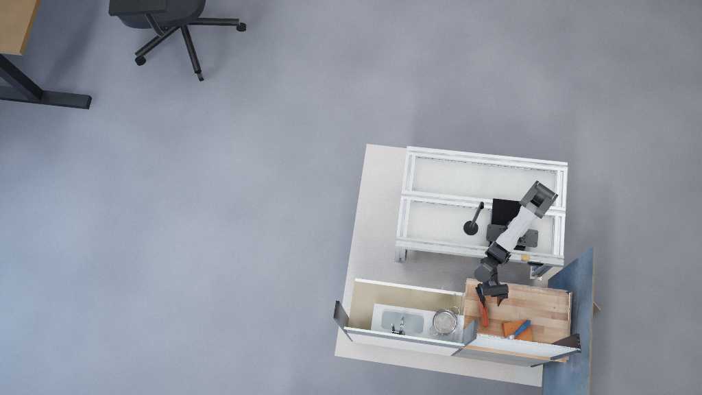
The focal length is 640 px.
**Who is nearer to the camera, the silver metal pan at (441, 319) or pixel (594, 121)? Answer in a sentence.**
Depth-wise, of the silver metal pan at (441, 319) and pixel (594, 121), the nearer is the silver metal pan at (441, 319).

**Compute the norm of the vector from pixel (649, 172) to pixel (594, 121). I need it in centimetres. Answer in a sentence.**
The distance from pixel (649, 172) to pixel (594, 121) is 36 centimetres.

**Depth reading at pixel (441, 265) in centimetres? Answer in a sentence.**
The distance from the camera to pixel (441, 265) comes out to 303 centimetres.

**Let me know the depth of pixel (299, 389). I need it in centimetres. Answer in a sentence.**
In this image, the depth of pixel (299, 389) is roughly 290 centimetres.

